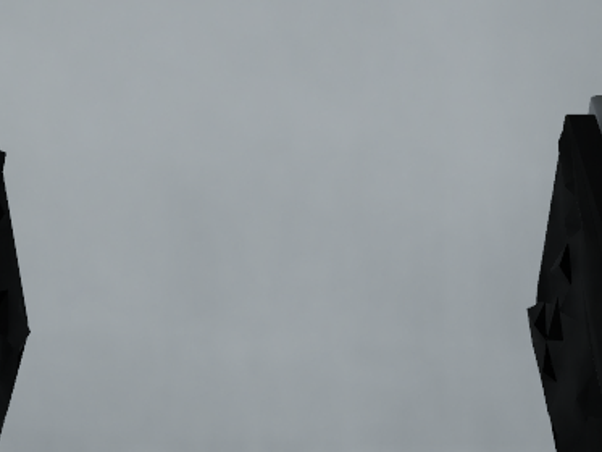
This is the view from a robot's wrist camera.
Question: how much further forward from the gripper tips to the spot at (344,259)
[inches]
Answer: Approx. 2.9 in

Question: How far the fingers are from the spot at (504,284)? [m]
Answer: Approx. 0.110 m

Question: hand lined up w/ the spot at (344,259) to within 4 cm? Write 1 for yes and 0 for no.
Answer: 0

